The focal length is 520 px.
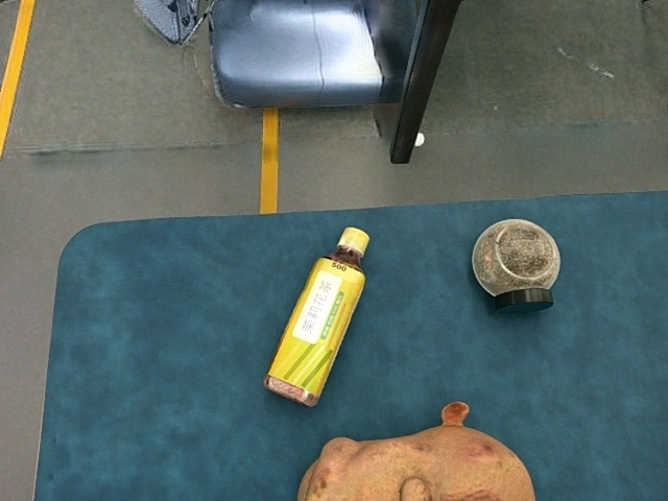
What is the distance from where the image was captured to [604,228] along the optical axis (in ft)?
2.151

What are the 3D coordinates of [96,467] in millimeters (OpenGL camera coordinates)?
(-255, -232, -554)

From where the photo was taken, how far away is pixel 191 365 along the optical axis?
1.938 ft

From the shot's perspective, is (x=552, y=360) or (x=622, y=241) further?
(x=622, y=241)

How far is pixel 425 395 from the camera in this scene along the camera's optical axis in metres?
0.584

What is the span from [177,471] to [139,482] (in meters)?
0.041

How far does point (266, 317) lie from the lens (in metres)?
0.610

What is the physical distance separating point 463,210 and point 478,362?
0.629ft

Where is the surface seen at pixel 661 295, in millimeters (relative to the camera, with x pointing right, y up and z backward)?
(397, -55, -627)

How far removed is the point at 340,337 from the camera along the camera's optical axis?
1.809 ft

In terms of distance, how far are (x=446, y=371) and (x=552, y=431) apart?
0.431ft

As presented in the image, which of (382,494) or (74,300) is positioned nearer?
(382,494)

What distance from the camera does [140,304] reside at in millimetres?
613

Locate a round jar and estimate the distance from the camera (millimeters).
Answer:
(537, 262), 566 millimeters

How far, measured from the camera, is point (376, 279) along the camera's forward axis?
628 mm

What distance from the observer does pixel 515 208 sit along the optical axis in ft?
2.174

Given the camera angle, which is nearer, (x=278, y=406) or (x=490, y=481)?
(x=490, y=481)

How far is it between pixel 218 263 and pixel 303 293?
0.131 meters
